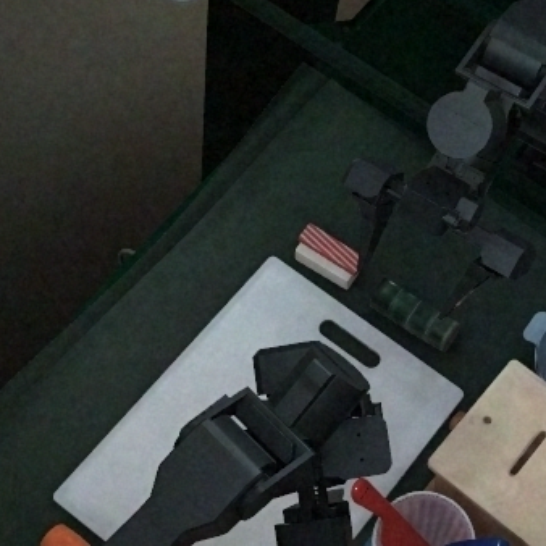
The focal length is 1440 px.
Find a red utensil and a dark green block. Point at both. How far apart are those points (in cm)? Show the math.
Red utensil: at (369, 495), depth ≈ 138.5 cm
Dark green block: at (407, 312), depth ≈ 162.4 cm
Gap in the image plane ≈ 15.4 cm
Depth gap = 162.4 - 138.5 = 23.9 cm
Straight-line distance = √(gap in the image plane² + depth gap²) = √(15.4² + 23.9²) = 28.4 cm
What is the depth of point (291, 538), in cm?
120.6
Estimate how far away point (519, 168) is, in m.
1.744
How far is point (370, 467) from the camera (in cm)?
117.8
